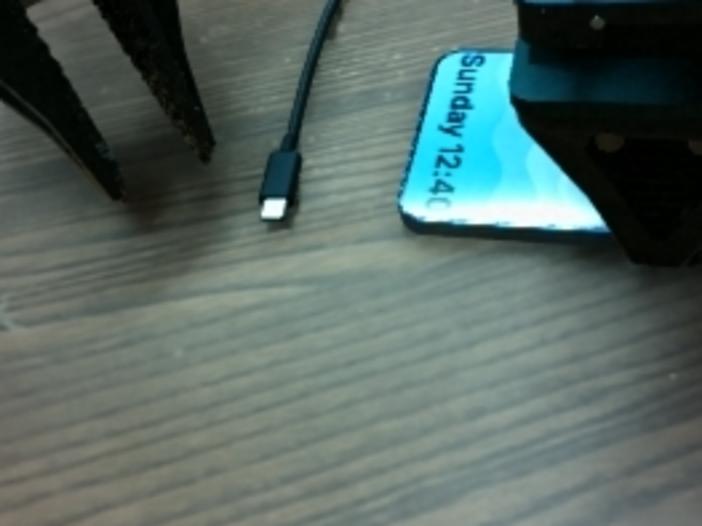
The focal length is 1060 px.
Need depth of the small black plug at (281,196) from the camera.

That's 34.1 centimetres.

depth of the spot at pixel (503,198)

Around 32.1 centimetres.

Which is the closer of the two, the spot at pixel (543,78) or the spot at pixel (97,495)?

The nearer one is the spot at pixel (543,78).

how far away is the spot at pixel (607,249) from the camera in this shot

31.3 centimetres from the camera.

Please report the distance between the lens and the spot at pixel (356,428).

Depth: 29.1 centimetres.

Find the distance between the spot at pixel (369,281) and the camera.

That's 32.2 centimetres.

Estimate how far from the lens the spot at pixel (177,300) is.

I'd say 33.1 centimetres.

